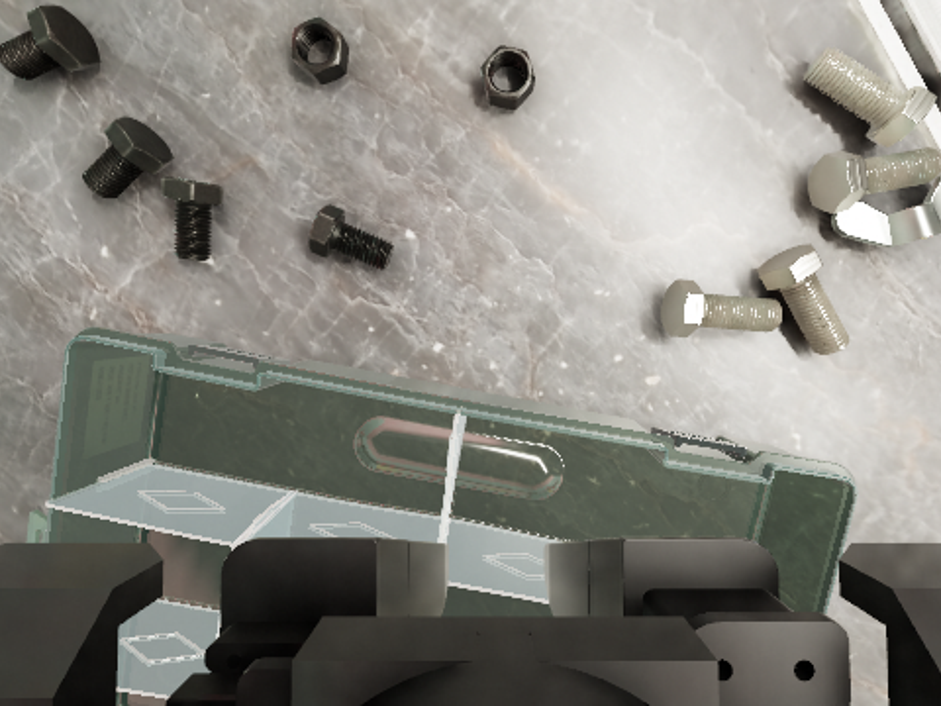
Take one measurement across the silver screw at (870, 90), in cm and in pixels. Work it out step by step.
Actual size ≈ 4.8 cm
Edge pixels: (823, 51), (914, 127)
Size in pixels = sqrt((914 - 823)^2 + (127 - 51)^2) = 119 px
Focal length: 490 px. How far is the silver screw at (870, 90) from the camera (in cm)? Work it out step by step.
Depth = focal length * actual size / size in pixels = 490 * 4.8 / 119 = 19.8 cm
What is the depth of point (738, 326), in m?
0.212
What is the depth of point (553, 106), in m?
0.218
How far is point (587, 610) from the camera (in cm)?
11.0
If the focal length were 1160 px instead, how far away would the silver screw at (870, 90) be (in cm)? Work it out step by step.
Depth = focal length * actual size / size in pixels = 1160 * 4.8 / 119 = 46.8 cm
